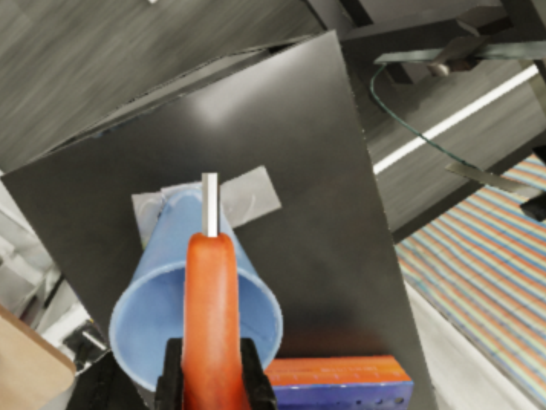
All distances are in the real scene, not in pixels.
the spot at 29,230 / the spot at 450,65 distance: 1288 mm
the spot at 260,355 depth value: 191 mm
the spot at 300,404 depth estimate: 373 mm
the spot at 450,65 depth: 354 mm
